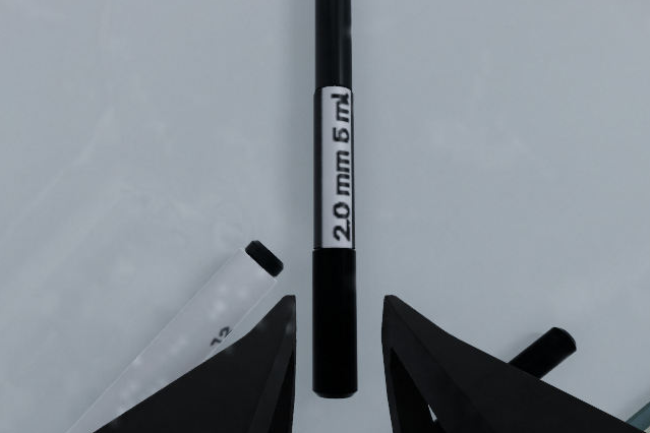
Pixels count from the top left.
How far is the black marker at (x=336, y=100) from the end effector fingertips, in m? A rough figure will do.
0.06 m.

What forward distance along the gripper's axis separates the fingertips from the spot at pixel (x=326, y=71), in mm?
47 mm.

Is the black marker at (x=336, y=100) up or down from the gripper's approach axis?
Up.

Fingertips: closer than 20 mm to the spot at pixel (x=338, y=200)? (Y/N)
N.

